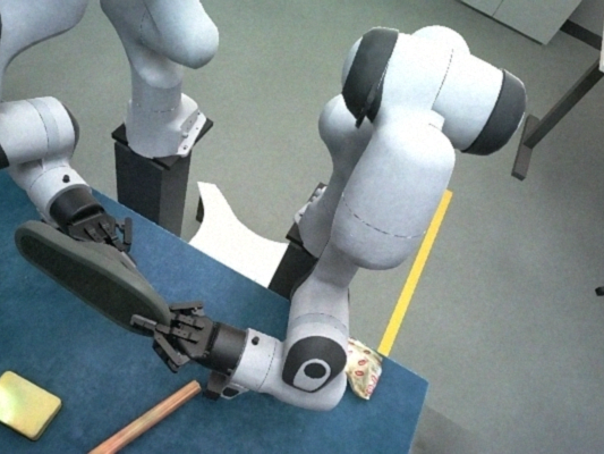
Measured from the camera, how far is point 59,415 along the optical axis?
2.651ft

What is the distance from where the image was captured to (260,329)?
999mm

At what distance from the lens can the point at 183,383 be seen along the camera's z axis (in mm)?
896

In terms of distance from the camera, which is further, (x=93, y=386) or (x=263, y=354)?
(x=93, y=386)

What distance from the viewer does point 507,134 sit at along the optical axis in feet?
1.798

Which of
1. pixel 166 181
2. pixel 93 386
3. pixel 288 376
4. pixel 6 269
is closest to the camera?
pixel 288 376

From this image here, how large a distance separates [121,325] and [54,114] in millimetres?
355

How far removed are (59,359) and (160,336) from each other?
0.287 m

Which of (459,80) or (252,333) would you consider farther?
(252,333)

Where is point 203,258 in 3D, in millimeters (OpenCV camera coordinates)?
(-220, 70, 1056)

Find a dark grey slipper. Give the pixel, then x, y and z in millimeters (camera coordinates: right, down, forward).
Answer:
[101,280], at (-301, 81, 704)

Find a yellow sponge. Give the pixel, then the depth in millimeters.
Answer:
(33, 413), 772 millimeters

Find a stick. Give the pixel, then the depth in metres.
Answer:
(118, 443), 0.790 metres

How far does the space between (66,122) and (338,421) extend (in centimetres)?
73.8

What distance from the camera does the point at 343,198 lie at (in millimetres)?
571

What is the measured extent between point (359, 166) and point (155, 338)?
0.401m

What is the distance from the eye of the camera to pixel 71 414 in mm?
814

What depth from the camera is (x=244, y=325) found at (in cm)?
99.5

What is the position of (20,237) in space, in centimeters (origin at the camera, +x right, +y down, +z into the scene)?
(-43.1, 1.6, 71.5)

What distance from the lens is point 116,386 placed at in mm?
859
